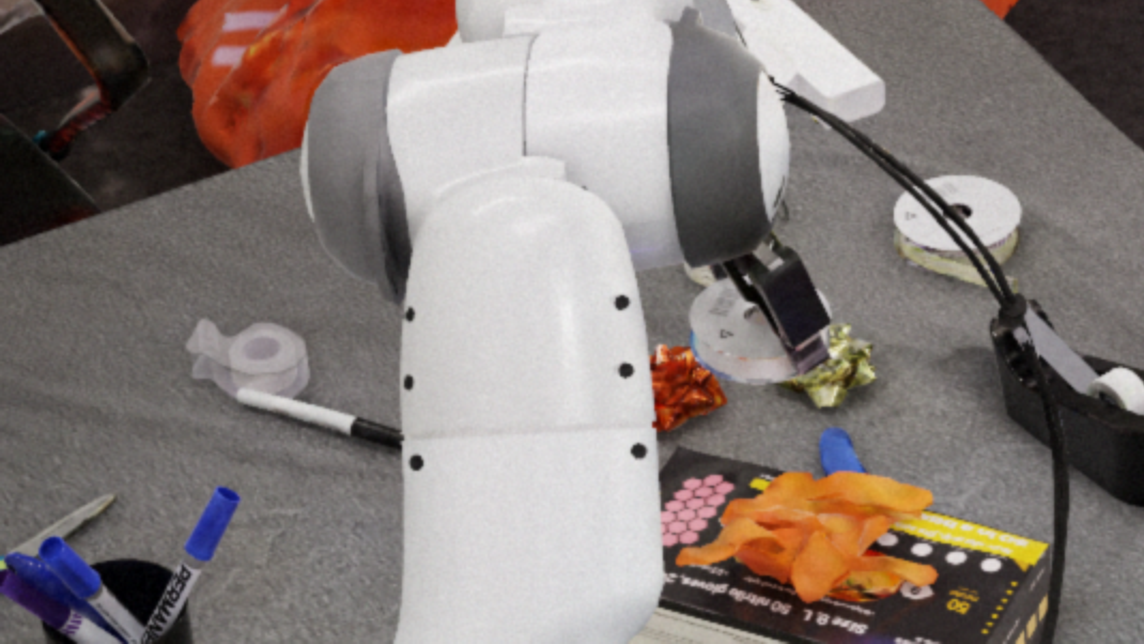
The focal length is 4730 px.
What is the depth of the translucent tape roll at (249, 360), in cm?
308.5
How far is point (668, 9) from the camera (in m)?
2.20
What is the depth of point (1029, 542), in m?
2.74
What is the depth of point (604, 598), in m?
2.00
